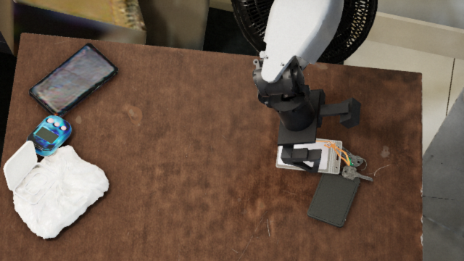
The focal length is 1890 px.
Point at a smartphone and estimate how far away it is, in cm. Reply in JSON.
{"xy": [54, 91], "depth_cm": 324.3}
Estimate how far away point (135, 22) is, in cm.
385.0
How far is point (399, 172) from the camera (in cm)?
324.0
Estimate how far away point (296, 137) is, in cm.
313.2
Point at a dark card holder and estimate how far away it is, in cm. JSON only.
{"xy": [332, 206], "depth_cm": 318.5}
